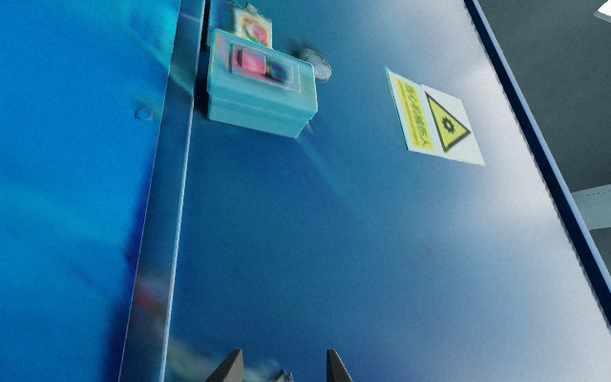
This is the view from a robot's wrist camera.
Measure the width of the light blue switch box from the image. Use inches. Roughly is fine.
4 inches

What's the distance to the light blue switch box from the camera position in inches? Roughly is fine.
7 inches

